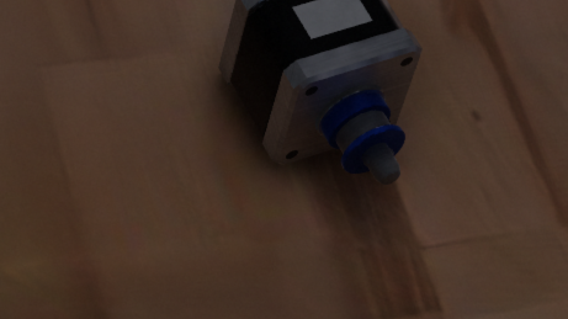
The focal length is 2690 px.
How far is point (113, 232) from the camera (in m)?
0.755
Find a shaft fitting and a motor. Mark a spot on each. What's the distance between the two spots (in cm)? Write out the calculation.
Shaft fitting: at (359, 115), depth: about 76.1 cm
Motor: at (336, 33), depth: about 76.0 cm
Offset across the image: about 2.4 cm
Depth offset = 76.1 - 76.0 = 0.1 cm
Distance = sqrt(offset across the image^2 + depth offset^2) = sqrt(2.4^2 + 0.1^2) = 2.4 cm
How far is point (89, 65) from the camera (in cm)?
78.9
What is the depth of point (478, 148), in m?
0.800
